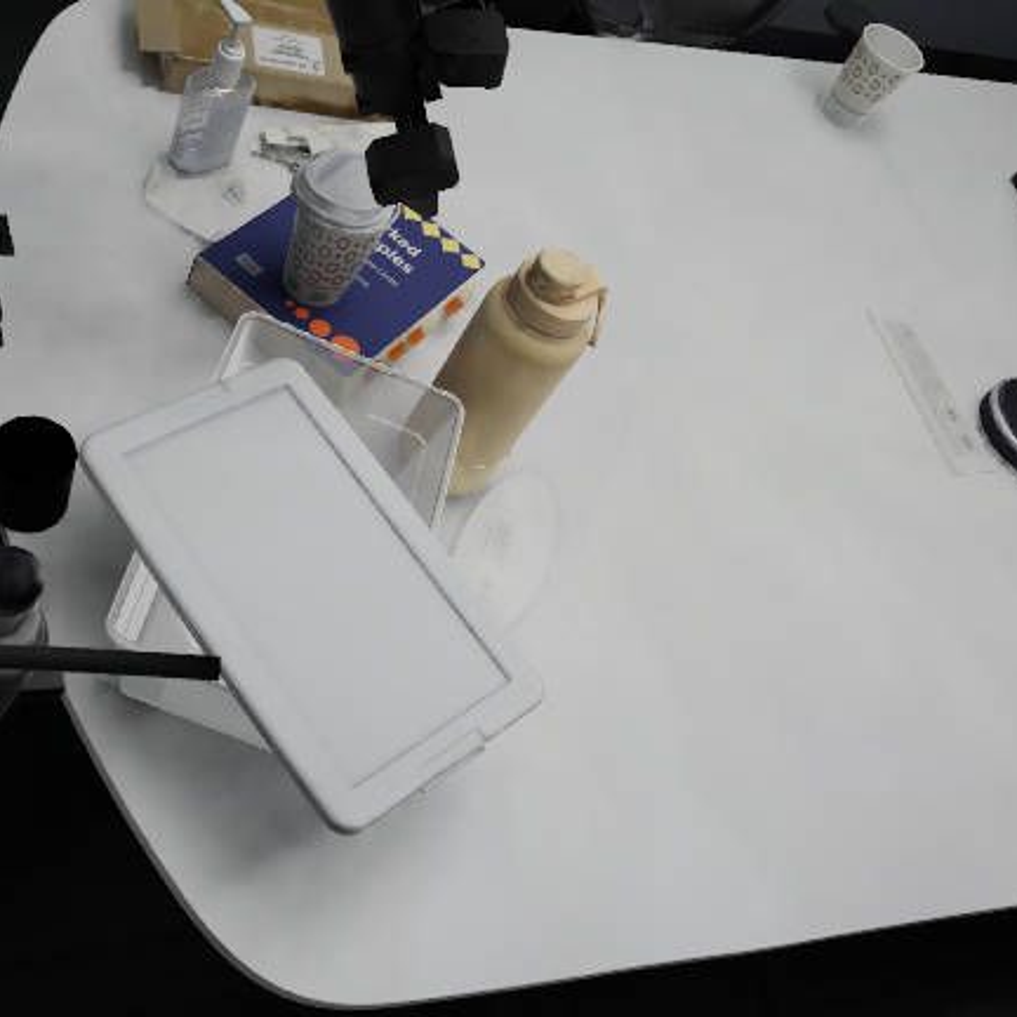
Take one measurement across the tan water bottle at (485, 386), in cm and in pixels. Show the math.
True span ≈ 8.6 cm
Endpoints: (447, 359), (531, 419)
Span in pixels = √((531 − 447)² + (419 − 359)²) = 103 px
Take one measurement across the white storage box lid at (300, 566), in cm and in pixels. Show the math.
True span ≈ 33.3 cm
Endpoints: (180, 398), (449, 774)
Span in pixels = √((449 − 180)² + (774 − 398)²) = 462 px
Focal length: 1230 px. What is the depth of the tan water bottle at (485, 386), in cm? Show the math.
Depth = focal length × true span / span in pixels = 1230 × 8.6 / 103 = 102.7 cm
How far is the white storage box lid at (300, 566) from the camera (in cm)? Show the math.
Depth = focal length × true span / span in pixels = 1230 × 33.3 / 462 = 88.7 cm
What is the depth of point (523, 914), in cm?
92.1
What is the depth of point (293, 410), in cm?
94.6
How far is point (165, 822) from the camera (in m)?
0.87
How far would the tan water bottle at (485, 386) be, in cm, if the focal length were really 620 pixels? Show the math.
Depth = focal length × true span / span in pixels = 620 × 8.6 / 103 = 51.8 cm
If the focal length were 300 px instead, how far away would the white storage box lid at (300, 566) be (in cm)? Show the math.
Depth = focal length × true span / span in pixels = 300 × 33.3 / 462 = 21.6 cm
